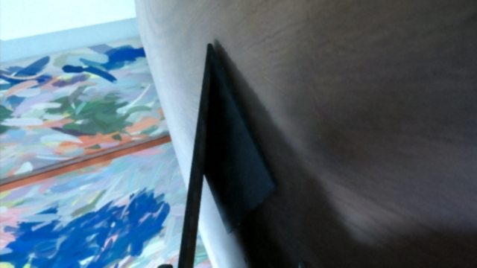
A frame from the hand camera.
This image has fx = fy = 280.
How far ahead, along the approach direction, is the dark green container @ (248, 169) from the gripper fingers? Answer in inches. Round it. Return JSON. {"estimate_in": 2}
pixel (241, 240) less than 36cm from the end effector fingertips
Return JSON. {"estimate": true}
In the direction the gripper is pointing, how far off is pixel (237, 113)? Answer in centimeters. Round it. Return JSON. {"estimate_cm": 5}
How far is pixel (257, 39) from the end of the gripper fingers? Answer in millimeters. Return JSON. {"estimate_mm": 77}
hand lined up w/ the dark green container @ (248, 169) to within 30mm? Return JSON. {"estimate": true}
